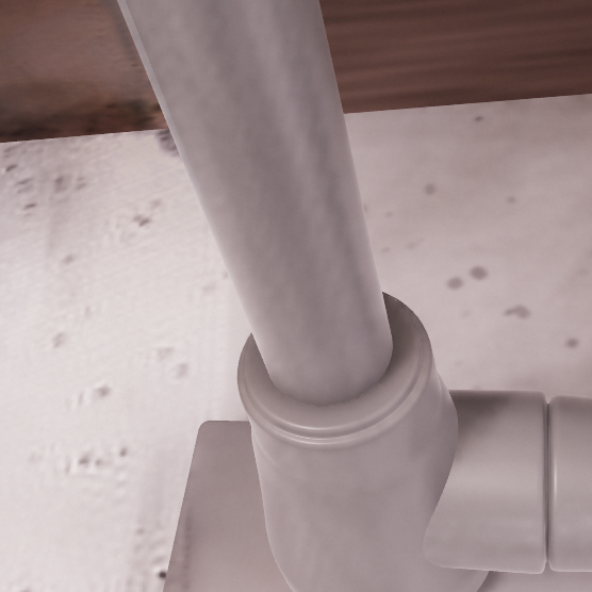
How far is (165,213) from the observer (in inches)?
11.03

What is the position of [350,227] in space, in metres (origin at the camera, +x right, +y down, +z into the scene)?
(0.006, -0.008, 0.118)

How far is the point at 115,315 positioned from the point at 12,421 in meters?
0.039

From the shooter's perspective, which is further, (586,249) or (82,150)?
(82,150)

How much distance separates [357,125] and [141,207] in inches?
2.57

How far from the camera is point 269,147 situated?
0.335 ft

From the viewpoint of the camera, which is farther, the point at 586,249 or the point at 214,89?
the point at 586,249

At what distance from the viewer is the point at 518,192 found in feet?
0.846

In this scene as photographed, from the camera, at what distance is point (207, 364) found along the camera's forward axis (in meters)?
0.244

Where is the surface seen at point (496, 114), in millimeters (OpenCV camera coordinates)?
(53, -48, 276)

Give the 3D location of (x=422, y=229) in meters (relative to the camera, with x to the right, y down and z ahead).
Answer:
(0.032, -0.017, 0.257)

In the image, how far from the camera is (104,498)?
22.6 centimetres

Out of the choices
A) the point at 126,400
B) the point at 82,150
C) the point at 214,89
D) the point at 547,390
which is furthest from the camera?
the point at 82,150

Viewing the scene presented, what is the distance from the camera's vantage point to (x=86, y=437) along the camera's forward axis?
0.780ft

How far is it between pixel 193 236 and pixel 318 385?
143mm

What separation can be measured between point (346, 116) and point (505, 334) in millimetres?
89

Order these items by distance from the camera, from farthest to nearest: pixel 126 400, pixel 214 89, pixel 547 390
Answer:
1. pixel 126 400
2. pixel 547 390
3. pixel 214 89

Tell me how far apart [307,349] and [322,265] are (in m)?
0.016

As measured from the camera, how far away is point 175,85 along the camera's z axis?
9.7cm

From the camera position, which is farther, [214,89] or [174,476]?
[174,476]

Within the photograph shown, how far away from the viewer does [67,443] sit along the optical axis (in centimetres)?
23.8

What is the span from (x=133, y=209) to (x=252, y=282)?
0.559 ft

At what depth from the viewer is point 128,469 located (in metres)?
0.230
